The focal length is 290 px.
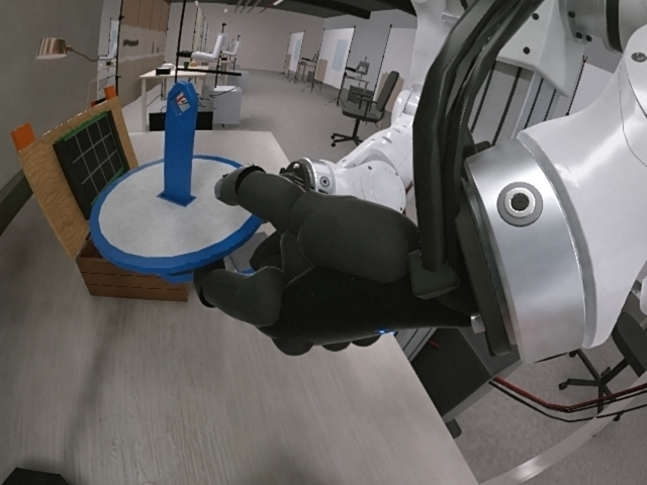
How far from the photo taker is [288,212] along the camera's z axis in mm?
129

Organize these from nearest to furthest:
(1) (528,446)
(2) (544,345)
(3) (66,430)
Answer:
(2) (544,345), (3) (66,430), (1) (528,446)

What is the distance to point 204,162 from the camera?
22.9cm

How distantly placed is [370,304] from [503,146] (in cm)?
7.4

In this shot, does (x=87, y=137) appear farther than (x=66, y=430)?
Yes

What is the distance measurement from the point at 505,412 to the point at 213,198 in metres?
1.48

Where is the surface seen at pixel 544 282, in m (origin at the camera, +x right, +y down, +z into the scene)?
(0.054, 0.010, 0.056)

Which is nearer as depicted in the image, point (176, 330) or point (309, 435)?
point (309, 435)

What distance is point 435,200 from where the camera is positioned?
3.14 inches

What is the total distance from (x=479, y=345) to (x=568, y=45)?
540 millimetres

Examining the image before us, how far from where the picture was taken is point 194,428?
0.22 meters

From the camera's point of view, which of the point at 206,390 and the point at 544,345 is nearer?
the point at 544,345

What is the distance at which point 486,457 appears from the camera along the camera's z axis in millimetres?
819

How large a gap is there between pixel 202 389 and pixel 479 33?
1.123 ft

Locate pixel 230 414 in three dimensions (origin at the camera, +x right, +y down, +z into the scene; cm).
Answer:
(-9.3, 17.4, 24.6)

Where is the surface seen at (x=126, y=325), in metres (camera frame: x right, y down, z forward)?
(-0.244, 0.104, 0.291)

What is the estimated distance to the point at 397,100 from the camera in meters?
0.52

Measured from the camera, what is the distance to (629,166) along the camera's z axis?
39 millimetres

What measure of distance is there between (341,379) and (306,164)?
0.25 metres

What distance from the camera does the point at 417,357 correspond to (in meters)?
0.65

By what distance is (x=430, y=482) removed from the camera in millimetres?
213

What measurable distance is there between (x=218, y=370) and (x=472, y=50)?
33.6cm

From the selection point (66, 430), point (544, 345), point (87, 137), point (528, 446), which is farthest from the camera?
point (528, 446)
